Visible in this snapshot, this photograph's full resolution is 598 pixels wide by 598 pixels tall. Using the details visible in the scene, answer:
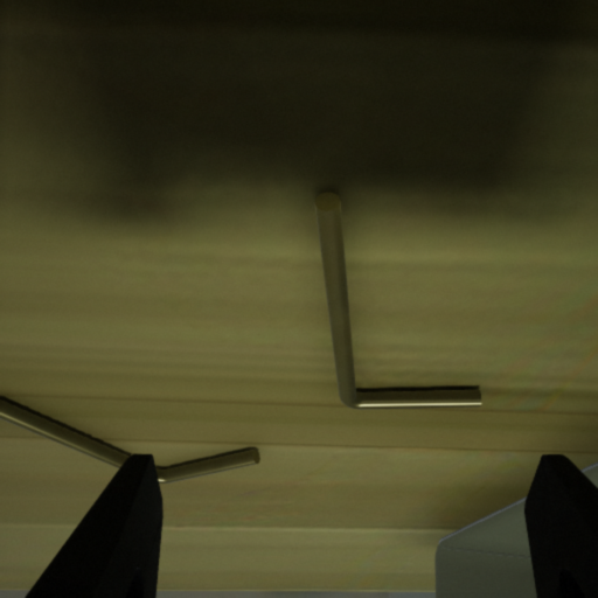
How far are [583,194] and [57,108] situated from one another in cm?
9.0

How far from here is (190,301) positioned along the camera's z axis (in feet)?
0.496

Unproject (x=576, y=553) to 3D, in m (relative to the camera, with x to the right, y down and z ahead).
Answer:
(0.035, 0.032, 0.088)

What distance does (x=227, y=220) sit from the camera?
0.129 meters

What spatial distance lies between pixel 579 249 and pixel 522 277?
1.3 centimetres

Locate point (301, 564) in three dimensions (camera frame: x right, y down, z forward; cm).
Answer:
(0.1, 12.6, 33.2)

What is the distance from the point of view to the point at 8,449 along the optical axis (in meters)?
0.215

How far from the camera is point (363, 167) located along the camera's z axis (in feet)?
0.390

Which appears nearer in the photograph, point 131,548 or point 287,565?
point 131,548

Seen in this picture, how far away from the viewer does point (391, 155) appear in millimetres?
117

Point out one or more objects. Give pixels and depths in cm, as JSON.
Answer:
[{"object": "hex key", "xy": [445, 398], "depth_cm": 18.3}]

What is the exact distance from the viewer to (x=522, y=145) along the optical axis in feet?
0.378

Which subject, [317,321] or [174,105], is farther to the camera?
[317,321]

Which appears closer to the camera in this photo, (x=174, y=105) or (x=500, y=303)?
(x=174, y=105)

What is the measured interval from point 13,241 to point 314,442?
11.3 centimetres

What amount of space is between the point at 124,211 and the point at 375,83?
5.1 cm

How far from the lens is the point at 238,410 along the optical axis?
19.5cm

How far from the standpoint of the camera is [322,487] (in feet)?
0.809
